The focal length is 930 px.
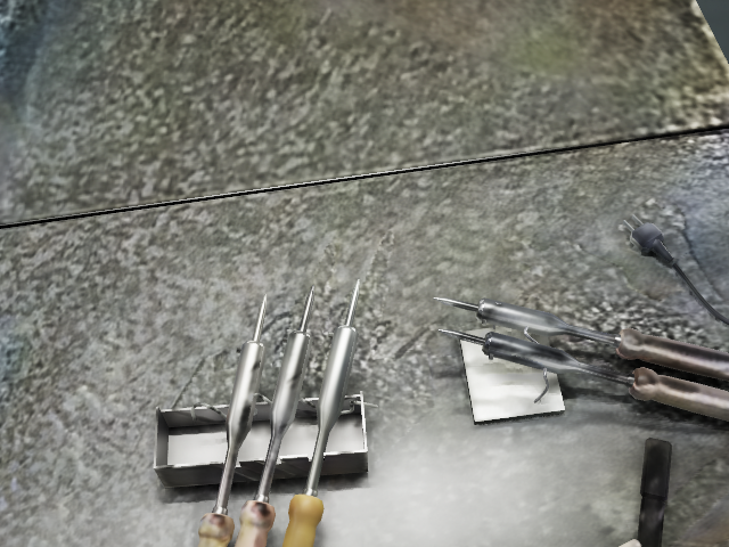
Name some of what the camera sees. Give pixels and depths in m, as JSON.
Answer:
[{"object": "soldering iron", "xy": [685, 394], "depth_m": 0.852}]

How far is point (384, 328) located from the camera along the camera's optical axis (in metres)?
0.933

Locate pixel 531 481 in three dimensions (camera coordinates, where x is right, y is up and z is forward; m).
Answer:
(0.152, -0.189, 0.847)

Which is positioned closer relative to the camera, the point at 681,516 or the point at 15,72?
the point at 681,516

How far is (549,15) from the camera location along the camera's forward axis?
1.164m

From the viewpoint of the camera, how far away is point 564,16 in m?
1.163

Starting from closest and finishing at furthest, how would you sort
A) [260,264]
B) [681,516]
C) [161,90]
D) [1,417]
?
1. [681,516]
2. [1,417]
3. [260,264]
4. [161,90]

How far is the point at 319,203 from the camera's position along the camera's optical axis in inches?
40.01

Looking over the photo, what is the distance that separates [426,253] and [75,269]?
0.369 metres

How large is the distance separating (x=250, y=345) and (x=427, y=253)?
9.27 inches

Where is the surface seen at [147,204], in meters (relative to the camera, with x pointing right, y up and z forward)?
(-0.238, 0.076, 1.019)

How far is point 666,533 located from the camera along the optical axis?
0.820m

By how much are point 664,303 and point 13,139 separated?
0.744 metres

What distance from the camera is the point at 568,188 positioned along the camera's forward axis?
1022 mm

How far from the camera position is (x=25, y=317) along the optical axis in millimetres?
946

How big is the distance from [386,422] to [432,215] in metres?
0.244

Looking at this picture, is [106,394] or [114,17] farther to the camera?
[114,17]

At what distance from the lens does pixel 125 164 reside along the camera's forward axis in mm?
1049
